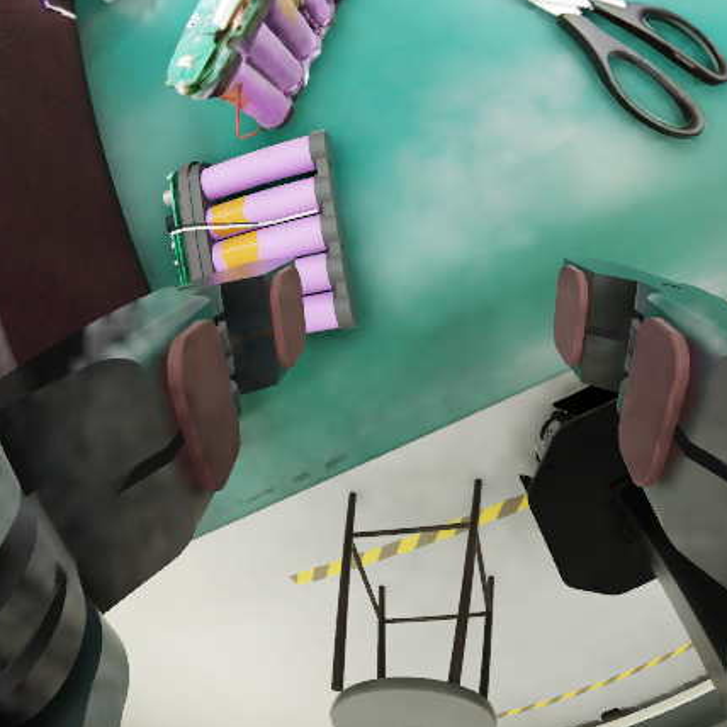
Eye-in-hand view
the black-handled scissors at (591,39) z-depth - 6 in
d(the black-handled scissors at (591,39), the surface at (185,481)) - 10 in
more distant: the purple battery pack at (201,214) or the surface at (323,578) - the surface at (323,578)
distance camera to the surface at (452,184) - 8 in
the surface at (294,549) depth estimate - 47 in
depth order the surface at (532,702) vs the surface at (185,481) - farther - the surface at (532,702)
straight-line distance the surface at (452,184) to the purple battery pack at (201,214) - 5 in
the surface at (462,712) depth (from camera) - 20 in
